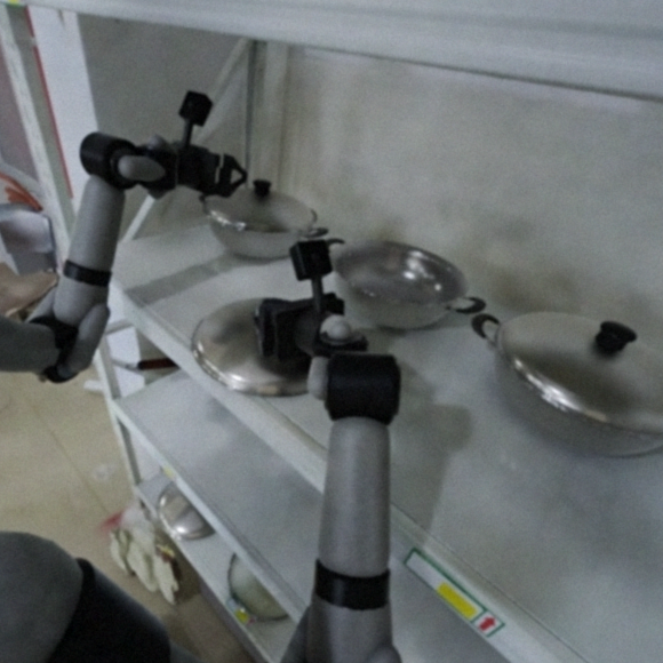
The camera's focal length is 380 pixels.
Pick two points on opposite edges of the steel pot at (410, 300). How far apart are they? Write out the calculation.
True span ≈ 24.1 cm
Opposite edges: (333, 281), (468, 287)
Span in the image = √((468 − 333)² + (287 − 281)²) = 135 px
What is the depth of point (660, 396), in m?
0.451
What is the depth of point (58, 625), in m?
0.150
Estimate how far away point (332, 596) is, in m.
0.297
